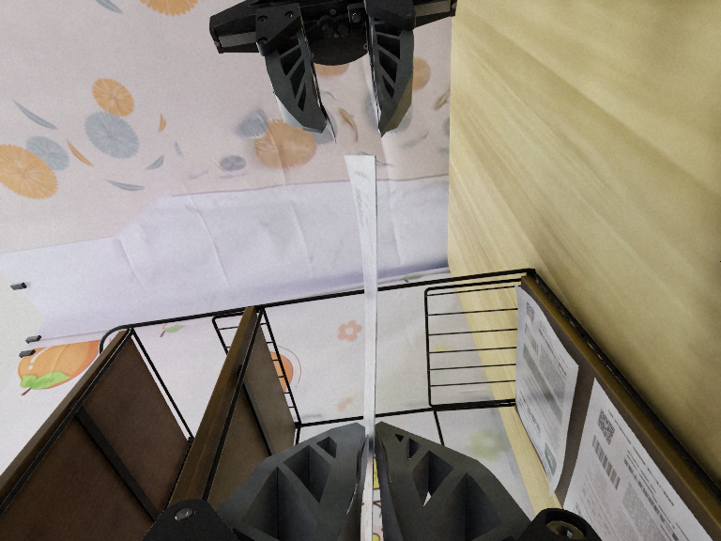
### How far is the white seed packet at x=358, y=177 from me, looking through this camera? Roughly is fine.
About 16 cm

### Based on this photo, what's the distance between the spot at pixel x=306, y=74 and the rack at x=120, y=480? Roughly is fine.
About 39 cm

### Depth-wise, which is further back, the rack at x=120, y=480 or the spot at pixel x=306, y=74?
The rack at x=120, y=480

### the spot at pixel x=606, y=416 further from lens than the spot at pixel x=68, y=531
No

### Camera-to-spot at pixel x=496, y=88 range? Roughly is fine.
About 44 cm

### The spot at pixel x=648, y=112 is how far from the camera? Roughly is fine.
About 21 cm

